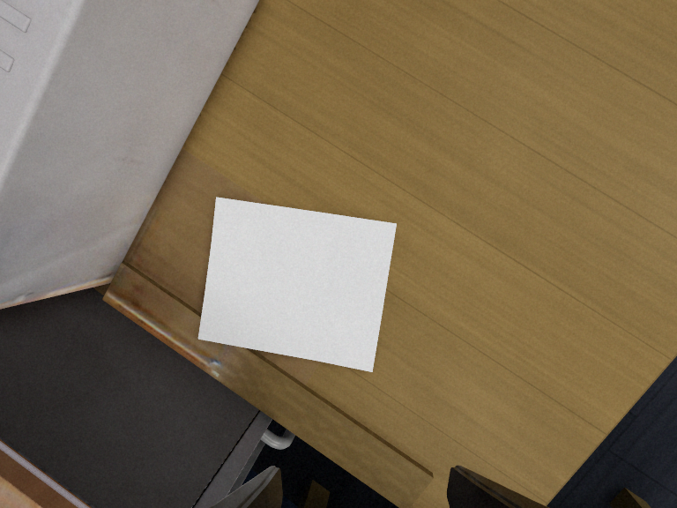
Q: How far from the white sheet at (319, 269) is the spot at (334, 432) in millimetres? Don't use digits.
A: one hundred twenty-nine millimetres
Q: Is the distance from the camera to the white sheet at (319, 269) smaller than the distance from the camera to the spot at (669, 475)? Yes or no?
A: yes
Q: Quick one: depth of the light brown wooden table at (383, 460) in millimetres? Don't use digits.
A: two hundred eighty-two millimetres
